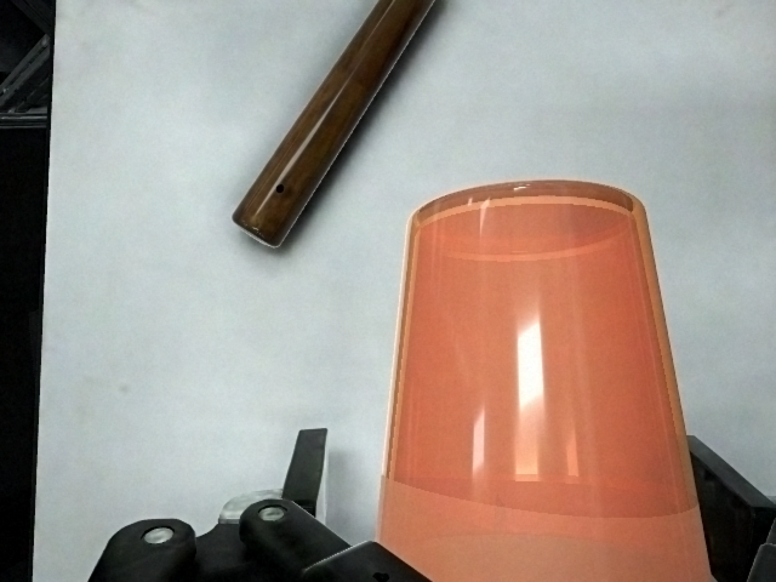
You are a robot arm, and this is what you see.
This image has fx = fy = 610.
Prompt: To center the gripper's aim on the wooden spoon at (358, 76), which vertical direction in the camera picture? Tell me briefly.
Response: The gripper should go up.

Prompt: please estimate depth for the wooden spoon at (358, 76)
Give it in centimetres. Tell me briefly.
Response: Close to 17.7 cm.

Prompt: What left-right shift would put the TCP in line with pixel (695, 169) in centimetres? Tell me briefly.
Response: 6.9 cm to the right, more or less.

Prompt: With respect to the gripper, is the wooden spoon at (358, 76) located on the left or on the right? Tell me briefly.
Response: Going by the photo, left.

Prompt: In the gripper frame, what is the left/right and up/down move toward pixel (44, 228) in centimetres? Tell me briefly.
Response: Adjust 13.0 cm to the left and 5.7 cm up.

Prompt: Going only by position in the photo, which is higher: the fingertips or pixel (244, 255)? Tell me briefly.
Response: In the photo, pixel (244, 255) appears higher than the fingertips.

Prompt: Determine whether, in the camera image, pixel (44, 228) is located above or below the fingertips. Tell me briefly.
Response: In the camera image, pixel (44, 228) is above the fingertips.

